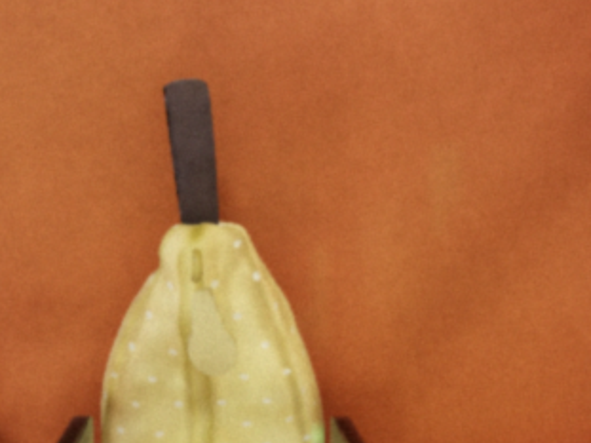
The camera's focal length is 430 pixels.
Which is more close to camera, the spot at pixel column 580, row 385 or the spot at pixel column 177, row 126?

The spot at pixel column 177, row 126.

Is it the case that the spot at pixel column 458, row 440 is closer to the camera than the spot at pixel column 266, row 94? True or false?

False.

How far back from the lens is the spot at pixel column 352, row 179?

17.0 cm.

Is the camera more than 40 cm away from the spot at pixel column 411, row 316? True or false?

False.

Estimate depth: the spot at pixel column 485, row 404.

20.8 cm.

